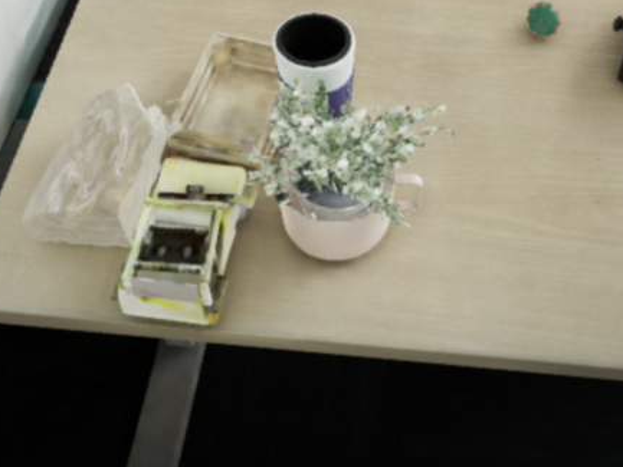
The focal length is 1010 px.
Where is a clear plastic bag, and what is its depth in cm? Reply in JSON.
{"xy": [121, 142], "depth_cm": 107.9}
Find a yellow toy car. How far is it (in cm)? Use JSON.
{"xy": [173, 244], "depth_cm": 99.5}
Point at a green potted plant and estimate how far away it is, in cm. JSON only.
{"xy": [333, 180], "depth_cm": 102.2}
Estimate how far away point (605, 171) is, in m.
1.20
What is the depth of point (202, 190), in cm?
106.8
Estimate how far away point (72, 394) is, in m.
1.80
